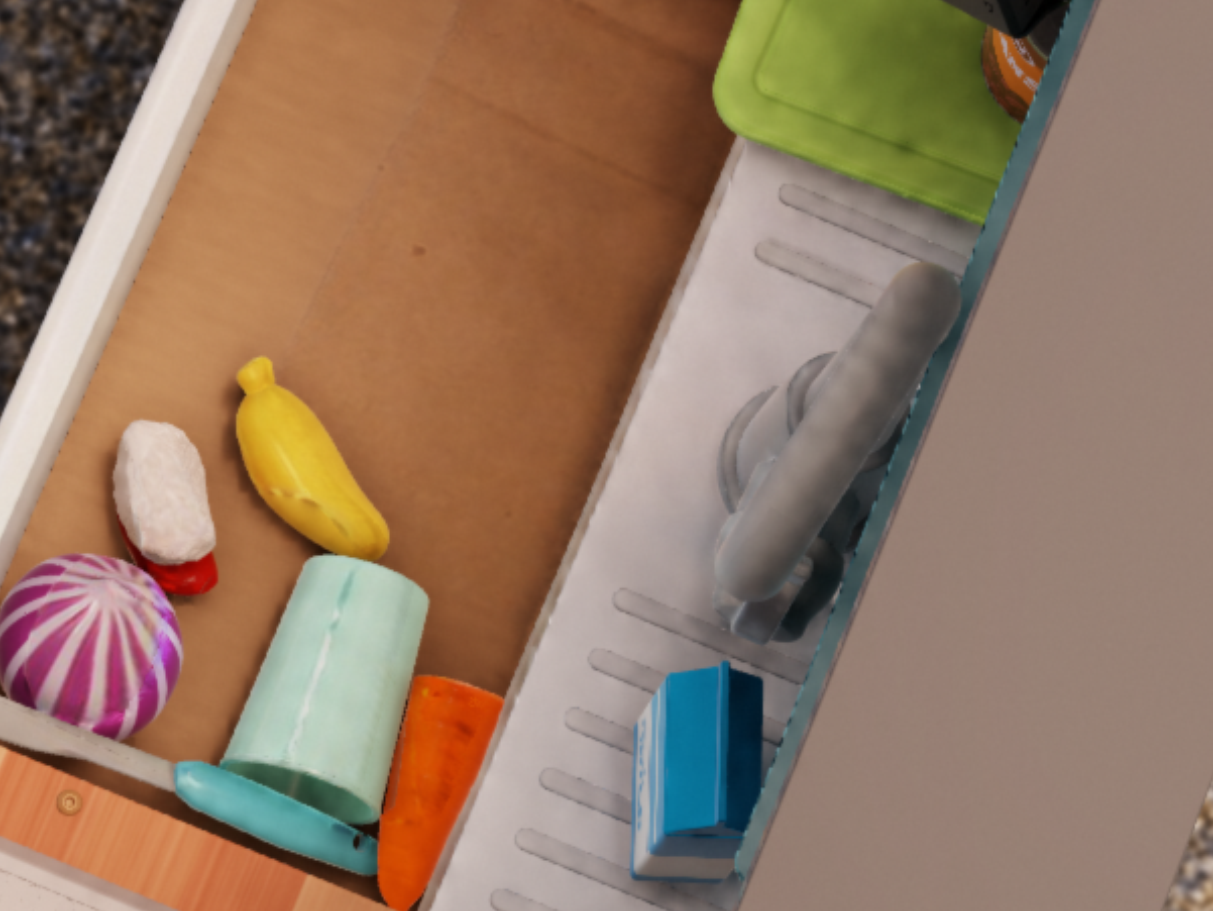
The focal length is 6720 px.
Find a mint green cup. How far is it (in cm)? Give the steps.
Pixel: (344, 625)
Edge pixels: (266, 653), (403, 711)
Size in the image = sqrt((403 - 266)**2 + (711 - 653)**2) = 149 px
Actual size ~ 4.2 cm
Distance from the camera = focal length * actual size / size in the image = 6720 * 4.2 / 149 = 189.4 cm
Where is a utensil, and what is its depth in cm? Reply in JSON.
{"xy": [336, 837], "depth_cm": 190.4}
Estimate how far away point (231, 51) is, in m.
1.97
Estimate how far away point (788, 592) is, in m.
1.78
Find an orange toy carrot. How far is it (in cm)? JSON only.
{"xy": [465, 726], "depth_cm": 189.8}
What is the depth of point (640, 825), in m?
1.82
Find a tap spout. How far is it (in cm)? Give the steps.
Pixel: (911, 318)
Edge pixels: (742, 599), (934, 264)
Size in the image = sqrt((934 - 742)**2 + (599 - 264)**2) = 386 px
Actual size ~ 9.5 cm
Distance from the camera = focal length * actual size / size in the image = 6720 * 9.5 / 386 = 165.4 cm
